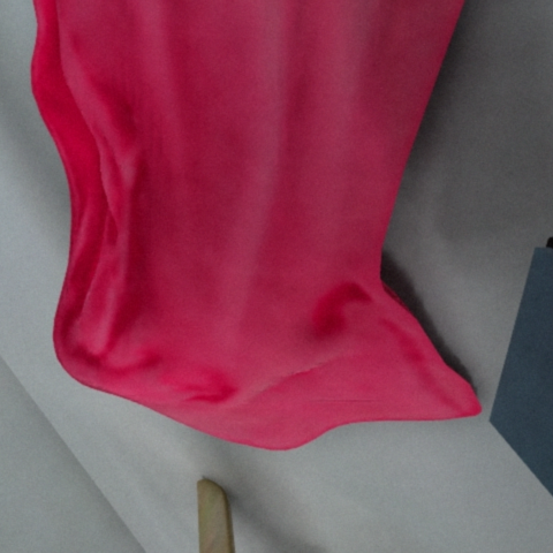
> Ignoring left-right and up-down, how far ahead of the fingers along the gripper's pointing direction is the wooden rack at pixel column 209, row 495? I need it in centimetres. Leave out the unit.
17.7
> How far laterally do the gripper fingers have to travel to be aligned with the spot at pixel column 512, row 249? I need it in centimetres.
right 6.6
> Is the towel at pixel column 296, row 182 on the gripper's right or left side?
right
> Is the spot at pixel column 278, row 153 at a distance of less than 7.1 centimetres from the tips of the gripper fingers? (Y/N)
Y
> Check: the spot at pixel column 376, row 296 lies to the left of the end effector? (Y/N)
N
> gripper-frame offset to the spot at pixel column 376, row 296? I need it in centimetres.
right 3.8; down 1.3; forward 4.2
